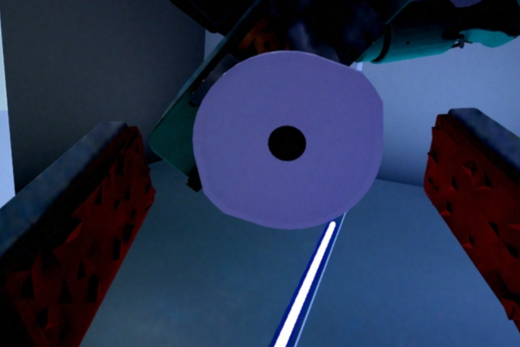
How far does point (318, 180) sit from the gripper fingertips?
1.6 cm
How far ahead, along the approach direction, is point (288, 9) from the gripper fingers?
8.1 cm
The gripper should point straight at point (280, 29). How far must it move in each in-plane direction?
left: 0.0 cm, up: 1.0 cm
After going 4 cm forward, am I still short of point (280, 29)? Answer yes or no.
yes
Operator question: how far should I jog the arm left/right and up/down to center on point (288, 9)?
right: 0.2 cm, up: 1.9 cm
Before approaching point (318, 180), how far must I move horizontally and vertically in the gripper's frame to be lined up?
right: 0.8 cm, down: 1.0 cm
